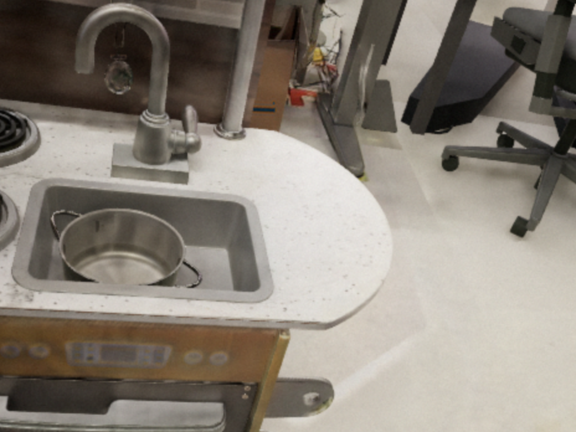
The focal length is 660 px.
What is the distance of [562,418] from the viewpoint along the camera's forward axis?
1410mm

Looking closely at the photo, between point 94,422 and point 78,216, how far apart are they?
22.0 cm

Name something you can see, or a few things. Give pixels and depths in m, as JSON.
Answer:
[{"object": "hanging utensil", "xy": [119, 72], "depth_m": 0.808}, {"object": "tap lever", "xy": [190, 142], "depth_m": 0.774}, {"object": "tap spout", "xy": [87, 57], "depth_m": 0.690}, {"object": "pot", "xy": [153, 251], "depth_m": 0.746}]

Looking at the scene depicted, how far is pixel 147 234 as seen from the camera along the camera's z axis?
0.74 m

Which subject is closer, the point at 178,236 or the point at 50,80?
the point at 178,236

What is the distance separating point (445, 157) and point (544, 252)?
45.0 centimetres

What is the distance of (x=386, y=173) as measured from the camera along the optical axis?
2.13 m

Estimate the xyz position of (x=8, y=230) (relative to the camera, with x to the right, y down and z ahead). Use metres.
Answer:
(-0.273, 0.014, 0.630)

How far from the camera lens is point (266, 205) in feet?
2.59

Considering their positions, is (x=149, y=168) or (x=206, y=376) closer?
(x=206, y=376)

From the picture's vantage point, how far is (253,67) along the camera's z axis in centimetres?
88.5

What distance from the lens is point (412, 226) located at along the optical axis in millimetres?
1903

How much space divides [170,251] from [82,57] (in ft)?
0.74

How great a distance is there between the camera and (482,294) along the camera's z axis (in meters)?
1.71

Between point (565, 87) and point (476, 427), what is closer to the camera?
point (476, 427)

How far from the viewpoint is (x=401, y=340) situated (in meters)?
1.50

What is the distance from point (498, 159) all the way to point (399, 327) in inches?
34.48

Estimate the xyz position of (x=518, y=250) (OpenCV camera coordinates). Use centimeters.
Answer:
(66.8, 10.0, 192.7)
